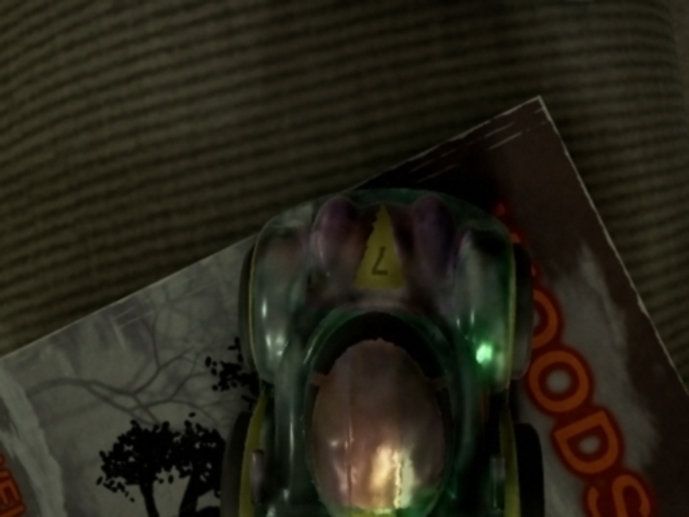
Q: Give me the range from the camera to the point at (102, 348). Measure in millimeters.
A: about 187 mm
Q: Is the point at (503, 474) nearer to the camera than the point at (45, 427), or the other way round?
A: the point at (503, 474)
Q: how far away is the point at (137, 152) from the point at (45, 427)
Measure in millimeters.
A: about 79 mm
Q: How far into the scene is the point at (617, 307), counting from the camera (millimeters)?
A: about 178 mm
Q: What's nearer the camera in this picture, the point at (672, 388) or the point at (137, 152)?
A: the point at (672, 388)
Q: Based on this photo, what's the distance between the point at (617, 307) and the point at (102, 348) (millimeters)?
A: about 122 mm
